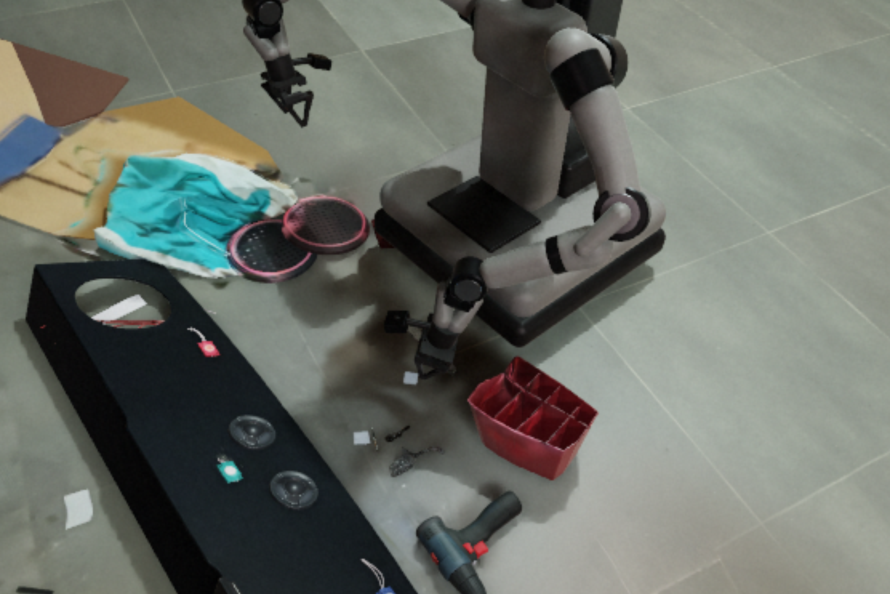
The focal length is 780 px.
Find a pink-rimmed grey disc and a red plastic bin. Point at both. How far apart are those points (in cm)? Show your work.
Pink-rimmed grey disc: at (298, 226), depth ≈ 183.3 cm
Red plastic bin: at (551, 429), depth ≈ 146.8 cm
Difference in the image plane ≈ 71.1 cm
Depth difference = 183.3 - 146.8 = 36.5 cm
Total distance = √(difference in the image plane² + depth difference²) = √(71.1² + 36.5²) = 79.9 cm
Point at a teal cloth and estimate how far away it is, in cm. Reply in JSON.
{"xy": [160, 239], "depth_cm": 174.2}
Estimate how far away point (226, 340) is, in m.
1.626
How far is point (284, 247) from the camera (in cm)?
181.0
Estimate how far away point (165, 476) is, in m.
1.283
